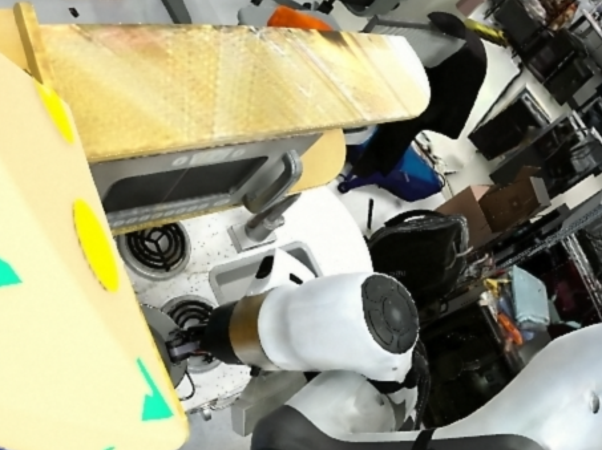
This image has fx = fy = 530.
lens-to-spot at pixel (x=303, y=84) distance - 60.1 centimetres.
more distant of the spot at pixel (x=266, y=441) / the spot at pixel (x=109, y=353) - The spot at pixel (x=266, y=441).
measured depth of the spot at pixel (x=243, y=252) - 97.7 centimetres.
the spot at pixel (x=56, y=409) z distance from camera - 15.5 centimetres.
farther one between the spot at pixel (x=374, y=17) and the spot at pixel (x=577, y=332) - The spot at pixel (x=374, y=17).
